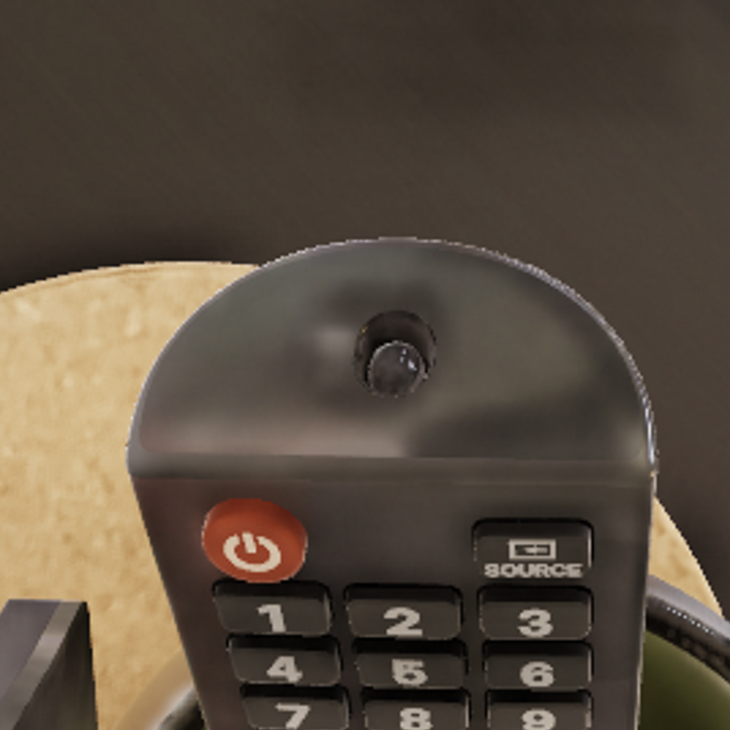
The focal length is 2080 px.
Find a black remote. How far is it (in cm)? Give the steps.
Pixel: (478, 608)
Edges: (180, 642), (642, 642)
Span in pixels = 642 - 180 = 462 px
Real span: about 4.3 cm
Depth = focal length * real span / span in pixels = 2080 * 4.3 / 462 = 19.4 cm
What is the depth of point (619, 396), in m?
0.171
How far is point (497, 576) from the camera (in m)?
0.177
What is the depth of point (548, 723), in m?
0.198
